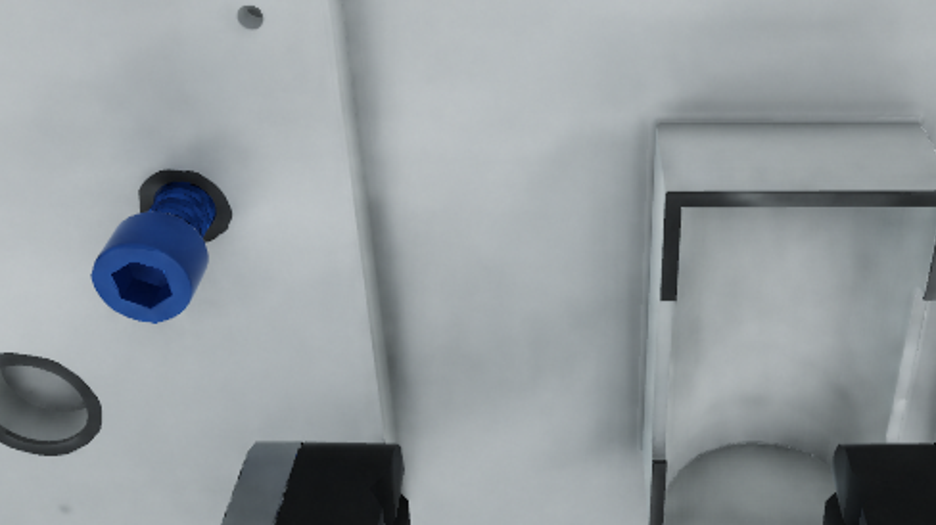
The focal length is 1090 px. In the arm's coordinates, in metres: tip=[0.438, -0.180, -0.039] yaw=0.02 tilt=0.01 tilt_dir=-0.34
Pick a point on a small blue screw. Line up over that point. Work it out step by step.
Small blue screw: pixel (123, 273)
Where the gripper would land: (604, 194)
Error right in the picture ≈ -0.063 m
Error up in the picture ≈ 0.003 m
Picture right, in the arm's axes = (cos(yaw), sin(yaw)) = (cos(0.02), sin(0.02)) = (1.000, 0.020)
Picture up, in the arm's axes = (-sin(yaw), cos(yaw)) = (-0.020, 1.000)
Move = error right · picture right + error up · picture up = -0.063 · (1.000, 0.020) + 0.003 · (-0.020, 1.000) = (-0.063, 0.002) m
Goal = tip + move = (0.438, -0.180) + (-0.063, 0.002) = (0.375, -0.178) m
Distance to move = √((-0.063)² + 0.002²) = 0.063 m
Lined up before the move (within 0.02 m)? 0.063 ≥ 0.02, so no
